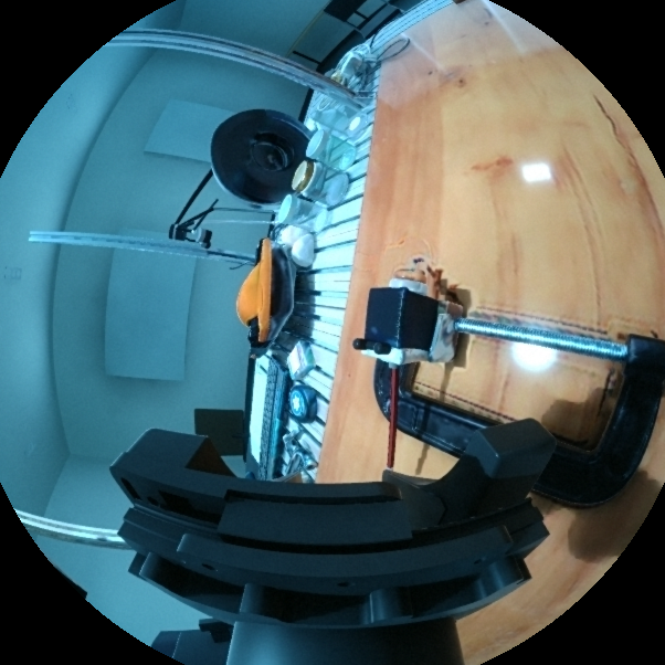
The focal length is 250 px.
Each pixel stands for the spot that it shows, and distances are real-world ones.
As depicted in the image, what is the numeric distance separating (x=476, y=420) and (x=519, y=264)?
0.472 feet

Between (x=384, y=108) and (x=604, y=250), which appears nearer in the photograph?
(x=604, y=250)

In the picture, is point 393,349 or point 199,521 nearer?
point 199,521

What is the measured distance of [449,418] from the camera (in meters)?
0.209

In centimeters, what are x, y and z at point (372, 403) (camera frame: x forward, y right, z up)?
(32.3, 5.4, -9.5)

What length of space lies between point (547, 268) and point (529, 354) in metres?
0.074

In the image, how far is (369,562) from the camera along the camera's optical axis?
22 mm

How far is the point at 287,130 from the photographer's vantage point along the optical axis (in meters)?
0.445

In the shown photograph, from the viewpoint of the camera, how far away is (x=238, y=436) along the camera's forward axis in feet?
5.192

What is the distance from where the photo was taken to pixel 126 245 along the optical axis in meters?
0.483

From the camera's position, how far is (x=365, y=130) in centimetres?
38.9

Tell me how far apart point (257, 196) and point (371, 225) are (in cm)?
29.5

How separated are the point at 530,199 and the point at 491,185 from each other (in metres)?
0.049

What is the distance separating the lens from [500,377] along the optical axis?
0.614ft

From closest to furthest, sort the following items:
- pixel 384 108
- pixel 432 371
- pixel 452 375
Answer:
pixel 452 375 < pixel 432 371 < pixel 384 108

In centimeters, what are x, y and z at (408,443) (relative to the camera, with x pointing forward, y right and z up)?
(26.6, 8.8, -13.0)

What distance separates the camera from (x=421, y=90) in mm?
258

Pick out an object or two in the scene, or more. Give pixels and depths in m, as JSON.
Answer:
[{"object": "silver metal fitting", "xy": [293, 447], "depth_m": 0.475}, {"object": "red pencil", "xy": [396, 381], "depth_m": 0.204}, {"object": "clear glass jar", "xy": [336, 113], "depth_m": 0.349}, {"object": "black keyboard", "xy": [271, 446], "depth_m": 0.556}, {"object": "small box", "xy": [302, 362], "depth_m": 0.459}]
